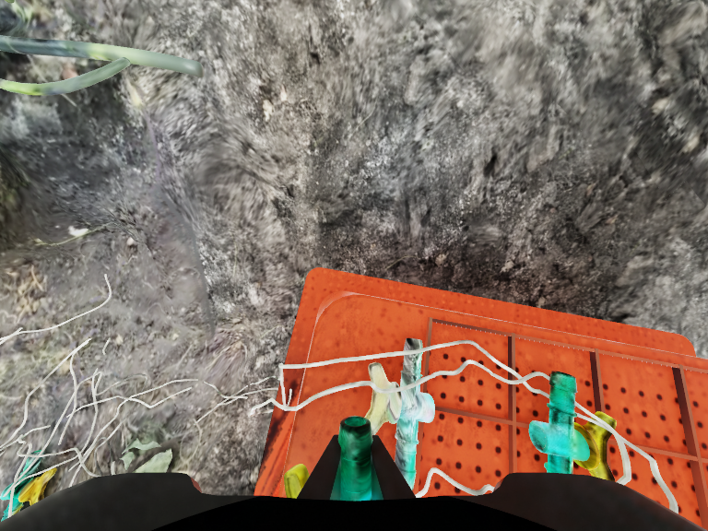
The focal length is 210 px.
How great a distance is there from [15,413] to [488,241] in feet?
3.037

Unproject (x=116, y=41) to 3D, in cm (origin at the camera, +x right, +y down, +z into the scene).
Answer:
(-36.8, -34.8, 33.1)

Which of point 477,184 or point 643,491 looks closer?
point 643,491

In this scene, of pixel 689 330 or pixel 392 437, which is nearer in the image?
pixel 392 437

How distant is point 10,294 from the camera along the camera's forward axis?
0.410 meters

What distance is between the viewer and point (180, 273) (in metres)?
0.397

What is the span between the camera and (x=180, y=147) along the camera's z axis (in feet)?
1.150

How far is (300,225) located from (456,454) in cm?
39.7

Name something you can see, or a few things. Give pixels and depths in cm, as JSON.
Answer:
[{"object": "valve", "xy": [37, 486], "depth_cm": 34.7}]

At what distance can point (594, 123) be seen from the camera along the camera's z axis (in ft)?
1.162

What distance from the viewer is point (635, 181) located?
14.52 inches

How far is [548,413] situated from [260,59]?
587mm

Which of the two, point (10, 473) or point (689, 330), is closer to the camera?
point (10, 473)

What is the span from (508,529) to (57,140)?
61.1cm

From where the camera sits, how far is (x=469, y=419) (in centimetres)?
18.0

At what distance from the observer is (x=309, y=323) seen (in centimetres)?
31.4

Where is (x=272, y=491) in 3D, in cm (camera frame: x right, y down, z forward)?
(-10.0, 27.6, 26.1)

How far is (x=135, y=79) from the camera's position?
32.7 centimetres
